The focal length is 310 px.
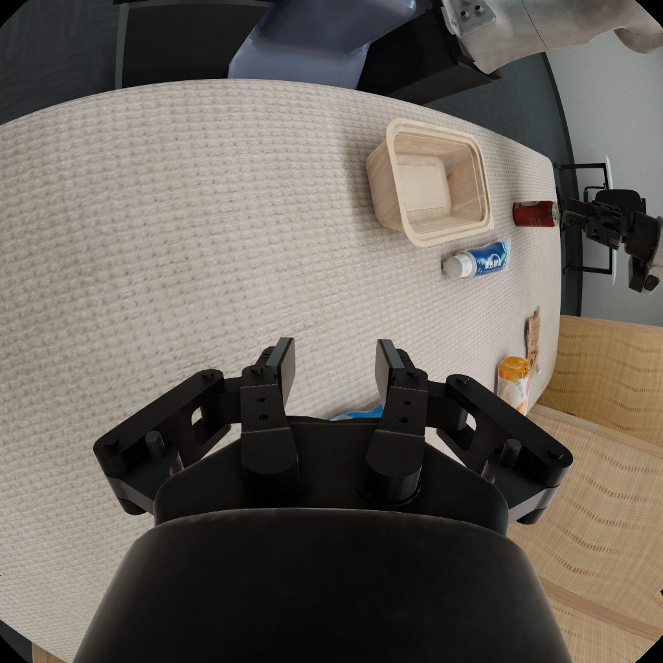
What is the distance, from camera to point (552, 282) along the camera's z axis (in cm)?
73.1

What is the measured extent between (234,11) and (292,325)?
331 mm

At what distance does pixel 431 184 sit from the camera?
34.6 cm

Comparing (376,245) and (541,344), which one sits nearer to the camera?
(376,245)

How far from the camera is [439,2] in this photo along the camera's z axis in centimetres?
29.5

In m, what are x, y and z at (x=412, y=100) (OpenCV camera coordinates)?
(0.183, -0.524, 0.551)

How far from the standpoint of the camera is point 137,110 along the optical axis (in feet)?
0.516

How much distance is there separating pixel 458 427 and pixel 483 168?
1.178 feet

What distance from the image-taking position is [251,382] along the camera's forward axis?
106 millimetres

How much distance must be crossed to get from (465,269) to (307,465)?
1.185 feet

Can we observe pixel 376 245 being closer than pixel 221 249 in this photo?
No

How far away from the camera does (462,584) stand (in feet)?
0.066

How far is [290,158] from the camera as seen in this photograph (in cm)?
23.9

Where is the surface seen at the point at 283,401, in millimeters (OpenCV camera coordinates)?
(-20, 30, 128)

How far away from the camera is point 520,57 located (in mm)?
320

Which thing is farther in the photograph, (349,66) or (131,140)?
(349,66)

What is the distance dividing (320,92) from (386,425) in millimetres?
306
